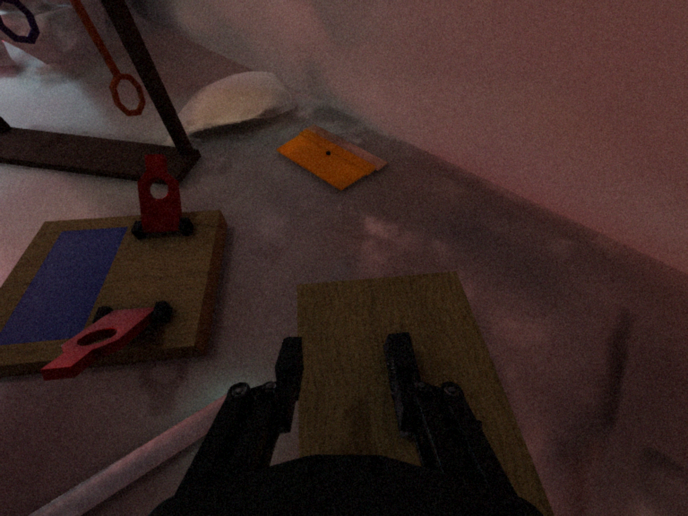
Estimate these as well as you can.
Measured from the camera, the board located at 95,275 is 0.34 meters away.
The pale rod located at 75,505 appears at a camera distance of 0.23 meters.
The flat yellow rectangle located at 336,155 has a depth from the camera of 0.54 meters.
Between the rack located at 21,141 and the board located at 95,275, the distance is 0.43 meters.
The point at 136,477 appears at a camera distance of 0.25 meters.
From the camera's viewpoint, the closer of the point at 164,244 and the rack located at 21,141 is the point at 164,244.
